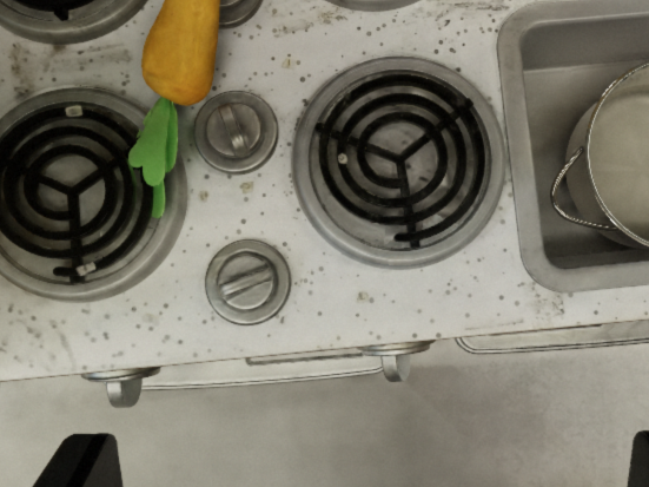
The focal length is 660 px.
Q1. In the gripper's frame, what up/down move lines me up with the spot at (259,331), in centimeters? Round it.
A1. 11 cm down.

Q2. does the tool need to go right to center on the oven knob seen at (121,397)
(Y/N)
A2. N.

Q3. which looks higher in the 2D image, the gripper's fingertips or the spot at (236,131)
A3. The spot at (236,131).

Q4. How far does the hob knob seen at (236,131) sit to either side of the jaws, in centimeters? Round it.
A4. 7 cm left.

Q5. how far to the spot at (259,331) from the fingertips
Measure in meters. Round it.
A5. ~0.31 m.

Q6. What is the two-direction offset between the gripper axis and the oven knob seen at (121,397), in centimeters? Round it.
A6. 15 cm left; 17 cm down.

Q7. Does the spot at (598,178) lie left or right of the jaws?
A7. Right.

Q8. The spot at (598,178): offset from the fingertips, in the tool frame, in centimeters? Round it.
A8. 18 cm right; 4 cm down; 38 cm forward.

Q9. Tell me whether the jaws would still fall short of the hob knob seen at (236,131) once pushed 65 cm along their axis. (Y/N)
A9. N.

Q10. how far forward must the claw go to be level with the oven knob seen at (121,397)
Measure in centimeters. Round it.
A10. ~30 cm.

